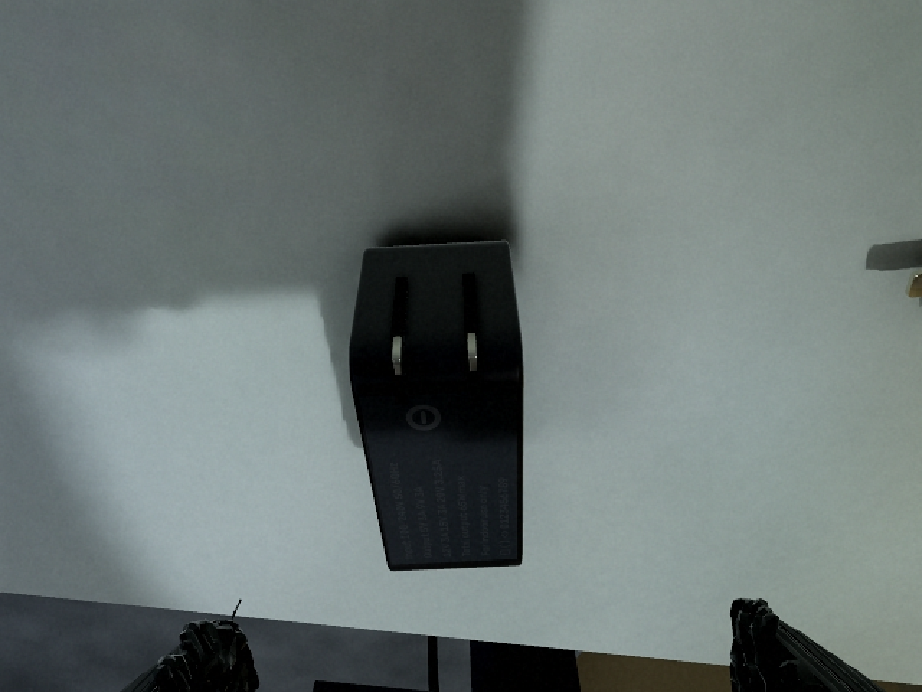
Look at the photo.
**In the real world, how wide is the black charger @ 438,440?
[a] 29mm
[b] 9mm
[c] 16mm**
a

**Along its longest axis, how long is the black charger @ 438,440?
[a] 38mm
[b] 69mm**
b

